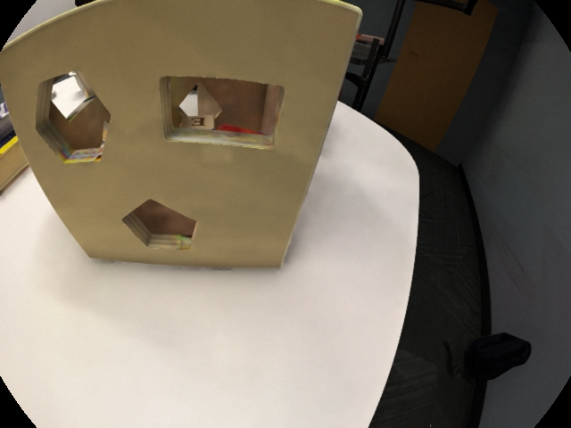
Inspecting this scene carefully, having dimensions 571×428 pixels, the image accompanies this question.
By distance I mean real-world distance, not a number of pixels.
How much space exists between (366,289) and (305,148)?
113mm

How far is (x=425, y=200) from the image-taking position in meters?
1.582

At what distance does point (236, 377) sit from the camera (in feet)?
0.312

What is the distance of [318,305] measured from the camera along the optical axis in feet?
0.435

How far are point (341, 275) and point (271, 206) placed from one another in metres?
0.082

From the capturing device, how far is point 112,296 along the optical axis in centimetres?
10.6

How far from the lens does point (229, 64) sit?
53 mm

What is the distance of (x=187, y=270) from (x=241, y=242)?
46 mm

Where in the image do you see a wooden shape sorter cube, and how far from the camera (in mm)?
(255, 177), 86 mm

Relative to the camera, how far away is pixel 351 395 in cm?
9.5

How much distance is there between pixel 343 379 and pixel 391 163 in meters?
0.265

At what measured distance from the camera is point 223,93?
0.173 metres

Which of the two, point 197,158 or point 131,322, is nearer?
point 197,158

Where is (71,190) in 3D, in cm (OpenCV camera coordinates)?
(-10.2, -1.1, 7.3)

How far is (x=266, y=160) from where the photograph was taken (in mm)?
81

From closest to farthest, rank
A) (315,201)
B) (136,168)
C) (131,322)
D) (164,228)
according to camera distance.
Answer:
(136,168) → (131,322) → (164,228) → (315,201)

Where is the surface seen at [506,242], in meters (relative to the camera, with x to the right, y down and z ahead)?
(1.476, 0.194, 0.988)

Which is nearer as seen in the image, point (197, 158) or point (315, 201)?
point (197, 158)
